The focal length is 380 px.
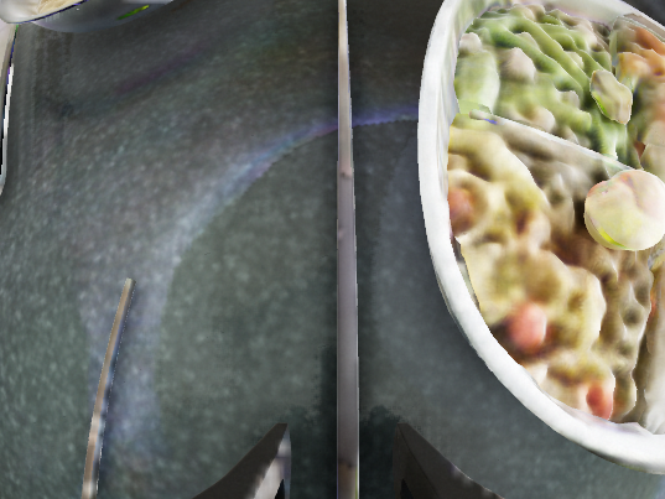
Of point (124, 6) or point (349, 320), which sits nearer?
point (349, 320)

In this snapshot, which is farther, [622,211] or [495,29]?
[495,29]

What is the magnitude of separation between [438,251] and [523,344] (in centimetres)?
3.6

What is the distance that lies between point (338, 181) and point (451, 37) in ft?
0.20

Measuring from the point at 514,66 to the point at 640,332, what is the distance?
0.09 metres

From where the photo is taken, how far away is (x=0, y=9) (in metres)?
0.12

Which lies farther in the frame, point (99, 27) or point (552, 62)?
point (99, 27)

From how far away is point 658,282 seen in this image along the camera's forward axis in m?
0.08

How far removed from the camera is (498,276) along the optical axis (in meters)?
0.09

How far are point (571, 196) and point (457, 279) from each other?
0.177 feet

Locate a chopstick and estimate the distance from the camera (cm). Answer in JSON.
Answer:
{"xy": [347, 367], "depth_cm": 10.7}

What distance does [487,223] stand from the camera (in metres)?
0.09

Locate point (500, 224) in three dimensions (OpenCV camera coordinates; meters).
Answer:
(0.043, -0.006, 0.089)

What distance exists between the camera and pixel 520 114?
102 millimetres

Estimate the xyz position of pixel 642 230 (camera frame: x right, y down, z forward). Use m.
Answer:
(0.079, -0.005, 0.074)

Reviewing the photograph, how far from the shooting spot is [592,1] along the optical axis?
0.11 metres

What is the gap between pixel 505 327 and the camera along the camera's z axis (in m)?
0.08

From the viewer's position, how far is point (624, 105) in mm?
94
